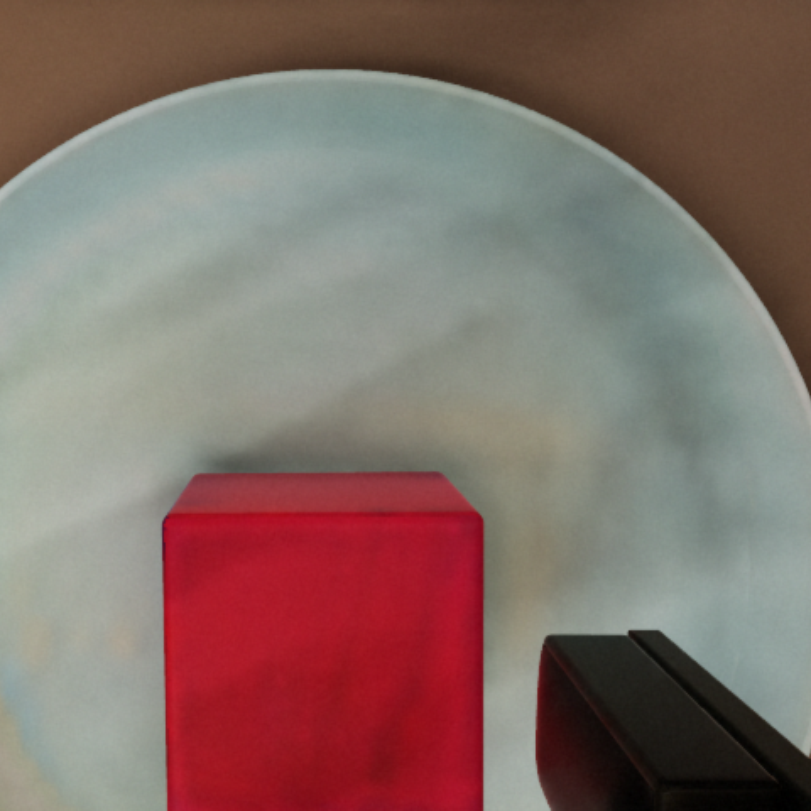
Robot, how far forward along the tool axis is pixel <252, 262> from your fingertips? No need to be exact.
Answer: 8 cm
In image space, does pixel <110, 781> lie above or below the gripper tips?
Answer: Below
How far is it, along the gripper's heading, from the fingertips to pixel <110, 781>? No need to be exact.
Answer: 8 cm
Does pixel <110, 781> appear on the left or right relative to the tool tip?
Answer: Left
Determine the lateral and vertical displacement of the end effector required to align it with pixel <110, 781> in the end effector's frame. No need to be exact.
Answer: 3 cm to the left, 5 cm down
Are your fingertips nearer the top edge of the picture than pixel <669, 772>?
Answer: Yes
